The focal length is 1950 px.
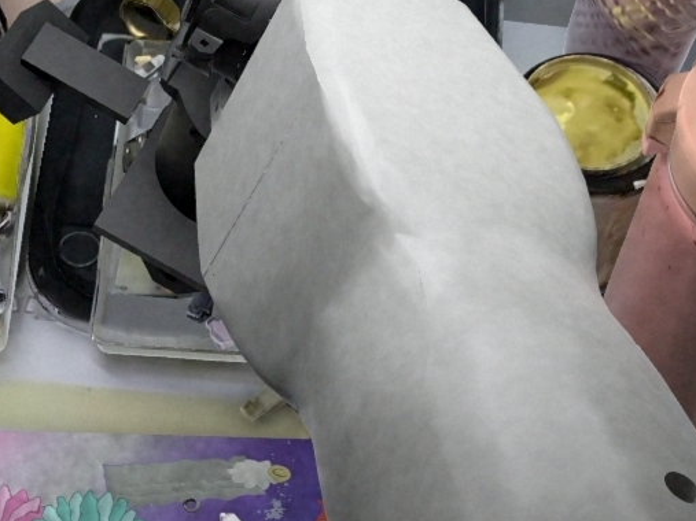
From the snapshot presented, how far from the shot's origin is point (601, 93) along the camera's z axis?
85.0 centimetres

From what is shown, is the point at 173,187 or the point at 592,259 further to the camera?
the point at 173,187

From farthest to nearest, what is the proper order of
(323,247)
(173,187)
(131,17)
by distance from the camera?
(131,17), (173,187), (323,247)

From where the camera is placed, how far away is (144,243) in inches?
30.19

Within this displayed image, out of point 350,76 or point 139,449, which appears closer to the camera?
point 350,76

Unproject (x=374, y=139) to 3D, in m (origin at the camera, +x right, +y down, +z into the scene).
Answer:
(0.007, -0.034, 0.553)

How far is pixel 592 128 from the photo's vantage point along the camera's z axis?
0.840m

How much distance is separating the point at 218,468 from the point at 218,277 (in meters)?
0.258

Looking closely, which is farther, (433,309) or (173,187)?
(173,187)

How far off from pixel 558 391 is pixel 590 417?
11 millimetres

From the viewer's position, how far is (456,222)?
54.5 centimetres

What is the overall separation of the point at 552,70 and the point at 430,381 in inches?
14.87

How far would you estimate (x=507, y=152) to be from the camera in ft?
1.904

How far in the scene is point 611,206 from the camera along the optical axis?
2.768 ft

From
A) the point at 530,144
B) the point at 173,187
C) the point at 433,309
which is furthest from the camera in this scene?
the point at 173,187

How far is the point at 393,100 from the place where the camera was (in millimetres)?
571

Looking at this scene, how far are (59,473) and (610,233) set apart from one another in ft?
0.862

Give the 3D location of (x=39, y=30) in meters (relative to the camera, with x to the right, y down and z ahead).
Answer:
(-0.123, -0.092, 0.779)

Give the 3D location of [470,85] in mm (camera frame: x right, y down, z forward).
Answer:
(38, -54, 601)

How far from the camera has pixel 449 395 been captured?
0.495 metres

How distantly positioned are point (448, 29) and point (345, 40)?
0.169 ft

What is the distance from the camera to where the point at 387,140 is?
0.555 metres

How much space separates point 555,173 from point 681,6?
274mm
